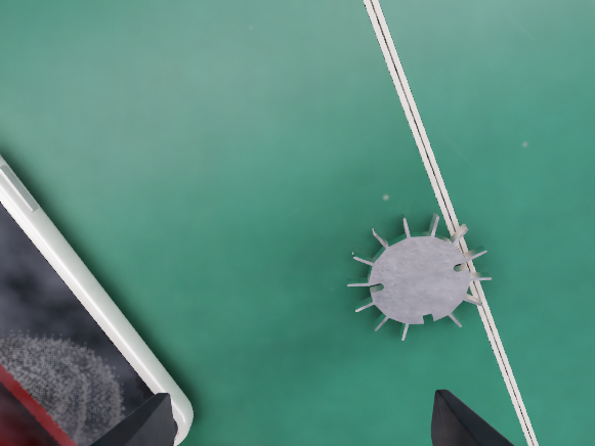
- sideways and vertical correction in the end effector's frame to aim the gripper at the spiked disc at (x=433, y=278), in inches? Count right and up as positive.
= [+1.7, +0.4]
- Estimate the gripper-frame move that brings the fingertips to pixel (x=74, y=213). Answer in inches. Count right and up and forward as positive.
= [-2.9, +1.3, +2.0]
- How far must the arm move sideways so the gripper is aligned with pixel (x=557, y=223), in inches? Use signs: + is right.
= +3.2
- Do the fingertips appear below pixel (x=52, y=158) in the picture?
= yes
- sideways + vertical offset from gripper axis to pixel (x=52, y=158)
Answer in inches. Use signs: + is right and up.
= [-3.0, +2.0]
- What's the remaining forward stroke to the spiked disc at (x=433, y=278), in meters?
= 0.044
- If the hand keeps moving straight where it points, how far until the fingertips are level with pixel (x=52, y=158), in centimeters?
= 5.1
